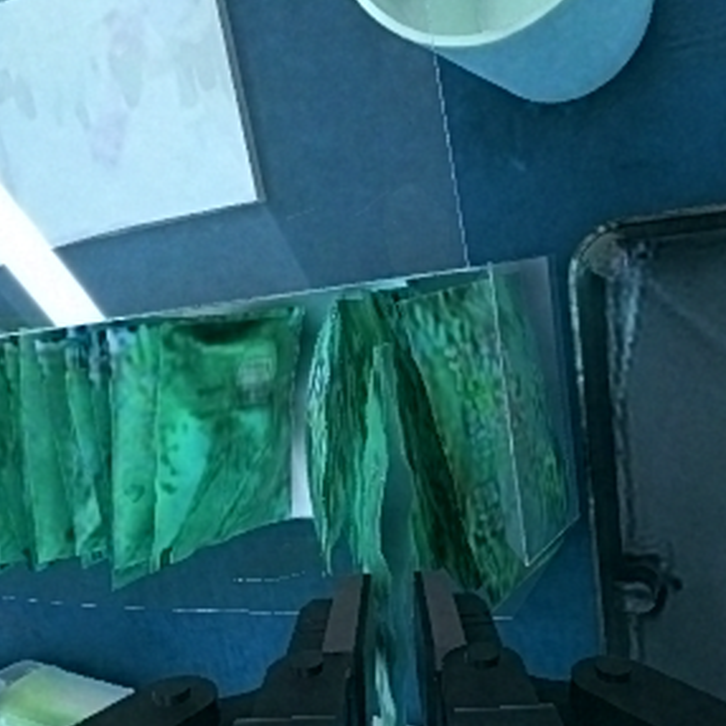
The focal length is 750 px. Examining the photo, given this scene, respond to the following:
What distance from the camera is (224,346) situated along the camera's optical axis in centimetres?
29.8

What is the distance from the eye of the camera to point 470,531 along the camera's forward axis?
0.721ft

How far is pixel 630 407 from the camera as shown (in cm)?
27.5

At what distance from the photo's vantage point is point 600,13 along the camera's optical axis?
0.207 m

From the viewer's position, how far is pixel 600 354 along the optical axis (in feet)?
0.884

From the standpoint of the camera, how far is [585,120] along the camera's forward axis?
278mm

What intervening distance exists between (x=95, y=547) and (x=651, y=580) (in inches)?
8.85

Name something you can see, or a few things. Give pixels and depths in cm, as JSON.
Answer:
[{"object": "green tea sachet", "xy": [392, 557], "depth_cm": 15.5}]

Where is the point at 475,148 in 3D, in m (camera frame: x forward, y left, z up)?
(0.297, -0.045, 0.081)

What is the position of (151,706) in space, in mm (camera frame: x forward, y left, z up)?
(99, 28, -47)

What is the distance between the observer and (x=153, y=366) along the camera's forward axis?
11.36 inches

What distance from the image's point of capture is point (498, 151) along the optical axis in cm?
29.3
